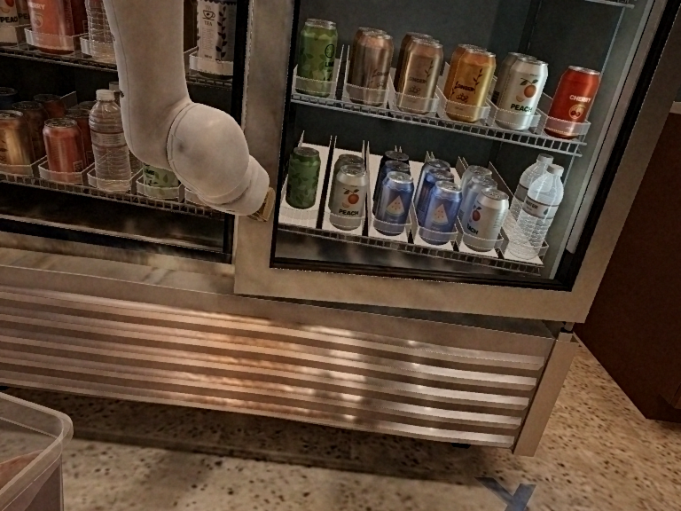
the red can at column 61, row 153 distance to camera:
90.0cm
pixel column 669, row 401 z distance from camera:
137.0cm
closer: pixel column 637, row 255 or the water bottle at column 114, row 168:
The water bottle at column 114, row 168
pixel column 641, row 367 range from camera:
150.0cm
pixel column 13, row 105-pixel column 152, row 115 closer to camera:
Pixel column 152, row 115
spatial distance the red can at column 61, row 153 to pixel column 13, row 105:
16.9cm
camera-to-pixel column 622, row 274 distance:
165.6cm
